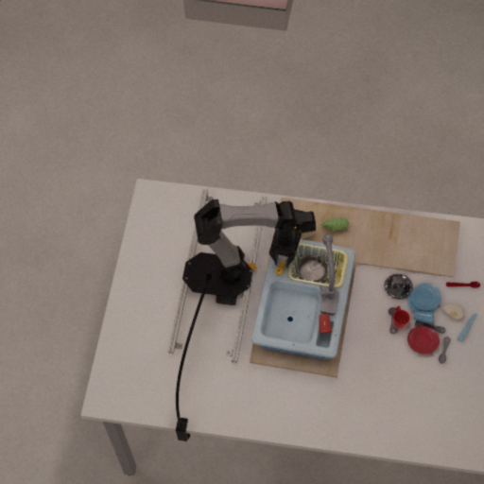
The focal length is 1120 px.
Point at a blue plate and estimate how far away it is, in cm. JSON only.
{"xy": [421, 292], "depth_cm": 374.5}
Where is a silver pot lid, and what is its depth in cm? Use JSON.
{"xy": [399, 287], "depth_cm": 375.5}
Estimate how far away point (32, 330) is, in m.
4.550
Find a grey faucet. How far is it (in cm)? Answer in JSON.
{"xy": [328, 306], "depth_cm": 361.4}
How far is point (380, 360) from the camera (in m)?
3.640
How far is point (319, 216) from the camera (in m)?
3.899
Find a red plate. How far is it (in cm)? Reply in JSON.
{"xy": [423, 345], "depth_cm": 365.3}
